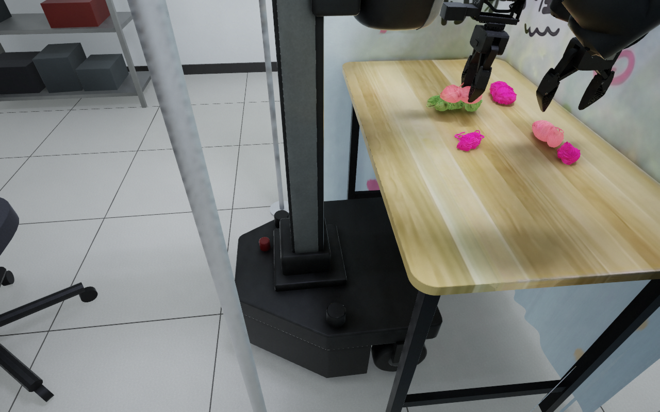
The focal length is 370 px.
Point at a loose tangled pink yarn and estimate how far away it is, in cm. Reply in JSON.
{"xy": [474, 141], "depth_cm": 88.5}
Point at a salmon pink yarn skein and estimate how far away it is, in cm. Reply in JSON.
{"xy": [450, 91], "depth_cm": 95.3}
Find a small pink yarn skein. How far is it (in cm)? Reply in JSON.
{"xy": [566, 150], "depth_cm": 84.6}
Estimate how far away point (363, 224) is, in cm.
135.8
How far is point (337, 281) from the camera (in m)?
1.131
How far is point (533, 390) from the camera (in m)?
1.023
